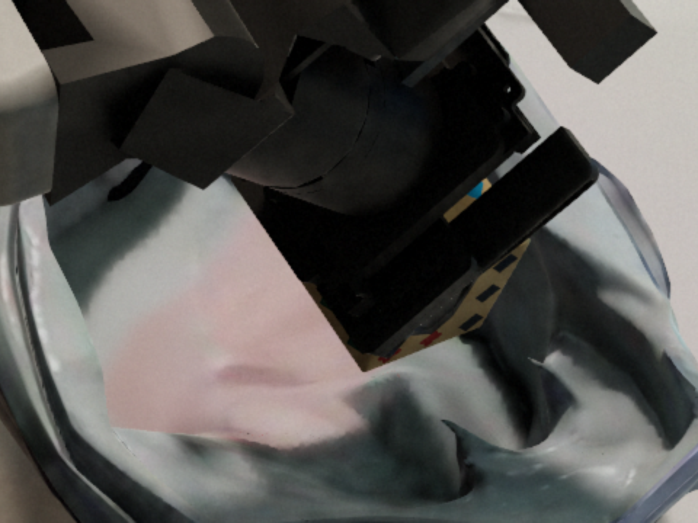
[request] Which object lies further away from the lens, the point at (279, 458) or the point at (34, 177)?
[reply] the point at (279, 458)
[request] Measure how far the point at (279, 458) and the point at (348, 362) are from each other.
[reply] 3.7 in
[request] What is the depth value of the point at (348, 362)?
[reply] 41.4 in
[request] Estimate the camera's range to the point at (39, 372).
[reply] 35.1 in
